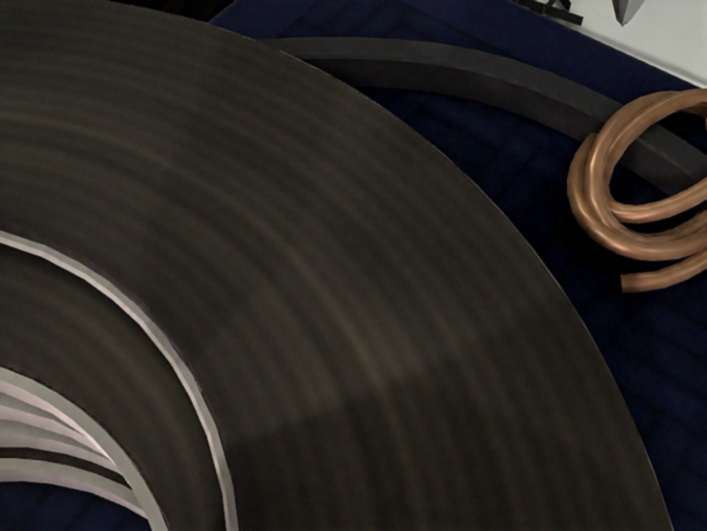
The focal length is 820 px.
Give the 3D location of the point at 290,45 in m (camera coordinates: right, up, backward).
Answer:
(-0.014, 0.050, -0.184)

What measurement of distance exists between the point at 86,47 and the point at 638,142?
111 millimetres

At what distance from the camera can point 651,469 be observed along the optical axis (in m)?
0.108

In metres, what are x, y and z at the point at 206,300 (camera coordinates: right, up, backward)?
(-0.022, -0.005, -0.123)

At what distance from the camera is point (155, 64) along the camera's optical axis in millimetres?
150

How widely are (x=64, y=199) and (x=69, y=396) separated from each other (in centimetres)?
3.3

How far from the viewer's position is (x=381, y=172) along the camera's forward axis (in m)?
0.136

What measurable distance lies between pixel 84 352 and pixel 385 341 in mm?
46

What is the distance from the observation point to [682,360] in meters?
0.152

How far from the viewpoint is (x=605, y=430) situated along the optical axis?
111mm

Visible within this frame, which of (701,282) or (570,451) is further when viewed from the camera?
(701,282)

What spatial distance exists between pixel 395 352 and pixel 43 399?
0.172ft

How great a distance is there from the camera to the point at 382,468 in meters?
0.108

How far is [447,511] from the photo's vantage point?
0.345 ft

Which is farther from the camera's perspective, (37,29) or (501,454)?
(37,29)

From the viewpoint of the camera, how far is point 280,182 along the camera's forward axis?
135 mm

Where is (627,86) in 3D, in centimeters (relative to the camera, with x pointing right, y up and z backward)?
(6.4, 4.2, -19.1)

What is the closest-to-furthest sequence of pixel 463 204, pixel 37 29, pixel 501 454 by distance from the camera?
pixel 501 454 < pixel 463 204 < pixel 37 29

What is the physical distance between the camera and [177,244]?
0.421 ft

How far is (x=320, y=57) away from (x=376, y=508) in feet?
0.362

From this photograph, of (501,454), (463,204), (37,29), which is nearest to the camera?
(501,454)

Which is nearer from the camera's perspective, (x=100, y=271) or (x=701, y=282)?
(x=100, y=271)
